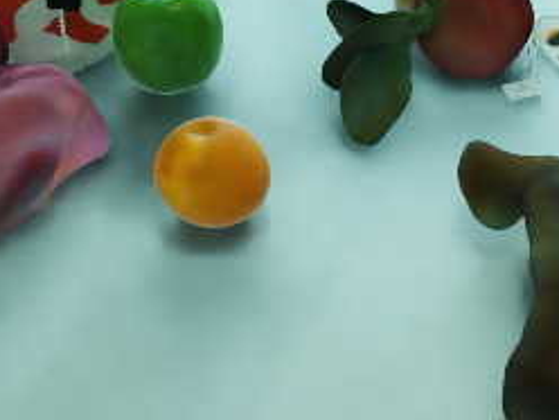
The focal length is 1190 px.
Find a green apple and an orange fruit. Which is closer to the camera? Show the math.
Green apple: pixel (165, 57), depth ~ 81.2 cm
Orange fruit: pixel (192, 179), depth ~ 71.4 cm
Depths: 71.4 < 81.2
Answer: orange fruit
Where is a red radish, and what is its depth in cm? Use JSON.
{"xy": [373, 80], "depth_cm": 80.4}
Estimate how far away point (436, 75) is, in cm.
84.8
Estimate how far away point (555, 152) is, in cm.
77.5
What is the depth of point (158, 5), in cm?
80.9
